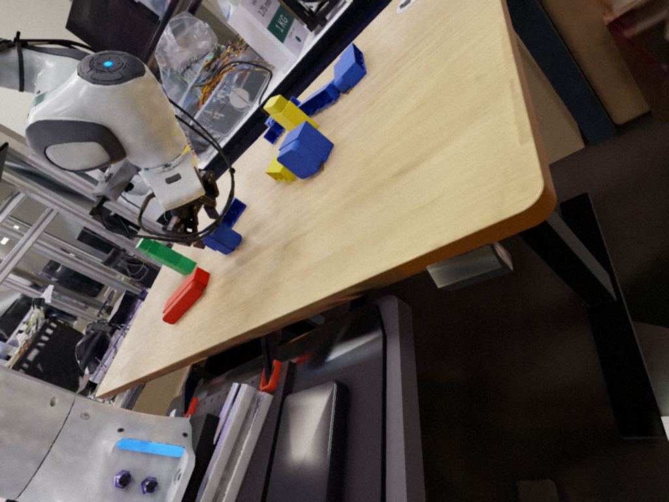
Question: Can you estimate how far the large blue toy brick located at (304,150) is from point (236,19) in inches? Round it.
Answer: roughly 29 inches

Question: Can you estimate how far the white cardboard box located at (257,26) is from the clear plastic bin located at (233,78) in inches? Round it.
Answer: roughly 10 inches

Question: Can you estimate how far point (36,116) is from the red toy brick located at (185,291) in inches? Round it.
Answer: roughly 16 inches

